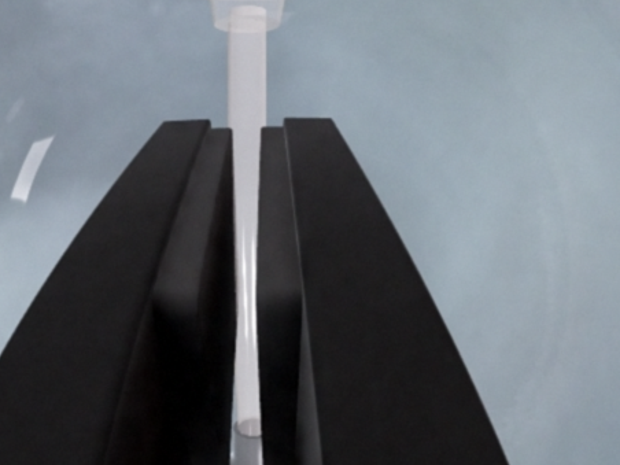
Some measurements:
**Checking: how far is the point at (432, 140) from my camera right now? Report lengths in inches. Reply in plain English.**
In camera coordinates, the point at (432, 140) has a depth of 4.4in.

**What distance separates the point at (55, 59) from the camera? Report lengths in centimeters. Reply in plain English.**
The point at (55, 59) sits 9.7cm from the camera.

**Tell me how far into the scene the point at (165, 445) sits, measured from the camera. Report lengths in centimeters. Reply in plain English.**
The distance from the camera to the point at (165, 445) is 2.8cm.

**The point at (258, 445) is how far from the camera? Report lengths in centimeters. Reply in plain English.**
Along the camera's viewing axis, the point at (258, 445) is 6.5cm out.

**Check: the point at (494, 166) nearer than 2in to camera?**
No.

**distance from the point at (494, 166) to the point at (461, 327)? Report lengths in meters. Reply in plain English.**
The Euclidean distance from the point at (494, 166) to the point at (461, 327) measures 0.042m.

